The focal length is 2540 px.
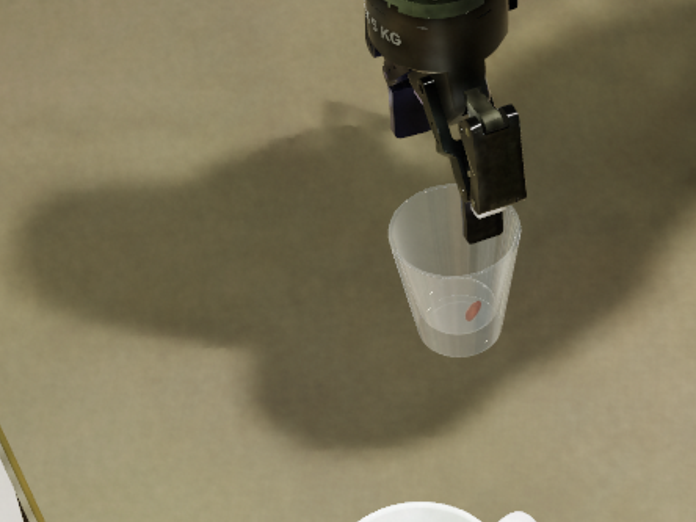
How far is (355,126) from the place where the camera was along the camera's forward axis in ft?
5.380

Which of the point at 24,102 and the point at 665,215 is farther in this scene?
the point at 24,102

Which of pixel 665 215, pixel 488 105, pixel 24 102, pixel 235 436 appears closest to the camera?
pixel 488 105

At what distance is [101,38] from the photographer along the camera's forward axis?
1.717m

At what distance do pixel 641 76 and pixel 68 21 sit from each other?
15.42 inches

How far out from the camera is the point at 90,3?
1742mm

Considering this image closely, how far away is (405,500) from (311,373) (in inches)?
4.40

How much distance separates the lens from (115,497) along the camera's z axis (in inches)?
56.84

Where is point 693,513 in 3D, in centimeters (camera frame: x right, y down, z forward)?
(19.2, 14.0, 140.7)

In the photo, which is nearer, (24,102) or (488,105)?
(488,105)

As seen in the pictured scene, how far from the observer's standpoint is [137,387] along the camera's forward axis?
1499 millimetres

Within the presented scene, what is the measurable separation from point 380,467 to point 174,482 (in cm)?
11.8

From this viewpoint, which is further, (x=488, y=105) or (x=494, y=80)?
(x=494, y=80)

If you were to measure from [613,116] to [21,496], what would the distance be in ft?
1.488

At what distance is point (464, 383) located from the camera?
148.4cm

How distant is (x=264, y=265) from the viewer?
1560 millimetres

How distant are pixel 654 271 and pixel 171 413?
0.304 metres

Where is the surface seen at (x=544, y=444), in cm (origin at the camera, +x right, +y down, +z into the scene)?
(11.2, 10.5, 144.8)

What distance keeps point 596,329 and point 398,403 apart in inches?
5.04

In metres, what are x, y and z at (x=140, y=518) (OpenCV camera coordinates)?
(-0.118, 0.145, 1.432)

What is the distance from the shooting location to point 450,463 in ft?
4.736

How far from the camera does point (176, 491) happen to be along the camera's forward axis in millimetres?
1444

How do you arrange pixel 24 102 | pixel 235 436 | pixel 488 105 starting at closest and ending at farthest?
pixel 488 105 < pixel 235 436 < pixel 24 102
